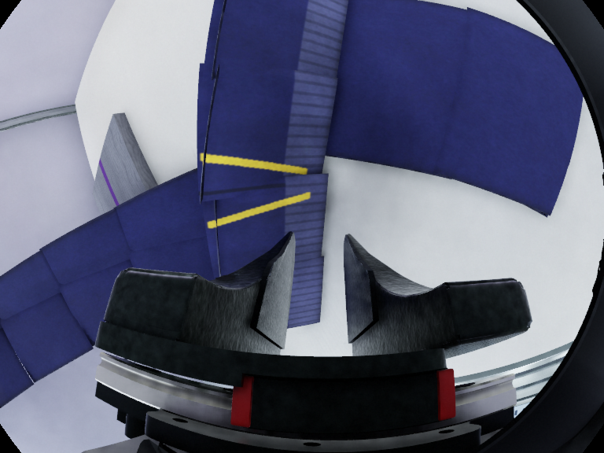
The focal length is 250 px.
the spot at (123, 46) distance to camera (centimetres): 23.2
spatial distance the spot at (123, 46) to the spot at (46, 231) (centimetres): 38.3
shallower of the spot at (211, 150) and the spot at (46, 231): spot at (211, 150)
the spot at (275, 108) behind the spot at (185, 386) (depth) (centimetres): 10.2
